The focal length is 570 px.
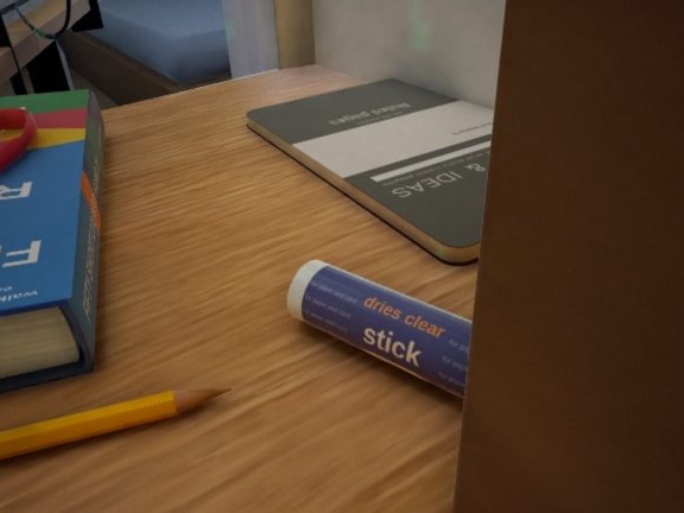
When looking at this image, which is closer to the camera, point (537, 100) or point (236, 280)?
point (537, 100)

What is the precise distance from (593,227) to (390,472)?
104 millimetres

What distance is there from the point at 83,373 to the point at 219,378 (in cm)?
4.6

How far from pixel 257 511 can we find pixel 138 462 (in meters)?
0.038

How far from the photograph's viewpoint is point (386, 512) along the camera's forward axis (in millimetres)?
144

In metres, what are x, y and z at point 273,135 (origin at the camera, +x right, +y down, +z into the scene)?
(-0.041, -0.073, 0.344)

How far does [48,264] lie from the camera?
186 mm

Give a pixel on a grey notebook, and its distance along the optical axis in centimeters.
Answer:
[415, 134], 33.1 centimeters

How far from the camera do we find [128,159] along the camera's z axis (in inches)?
13.35

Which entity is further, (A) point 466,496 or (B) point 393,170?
(B) point 393,170

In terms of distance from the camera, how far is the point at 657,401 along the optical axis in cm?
7.3

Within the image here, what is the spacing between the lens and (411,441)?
16.2cm

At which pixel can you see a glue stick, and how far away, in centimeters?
(409, 324), 17.3 centimeters

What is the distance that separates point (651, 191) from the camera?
0.210ft

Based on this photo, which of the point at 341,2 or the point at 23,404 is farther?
the point at 341,2

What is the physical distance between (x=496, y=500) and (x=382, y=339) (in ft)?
0.232

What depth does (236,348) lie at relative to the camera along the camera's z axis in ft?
0.644

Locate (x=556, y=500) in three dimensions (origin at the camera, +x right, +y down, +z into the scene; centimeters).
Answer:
(3.5, 4.0, 9.6)

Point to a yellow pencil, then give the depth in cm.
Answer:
(75,430), 16.1 cm

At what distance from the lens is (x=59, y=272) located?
18.2 centimetres
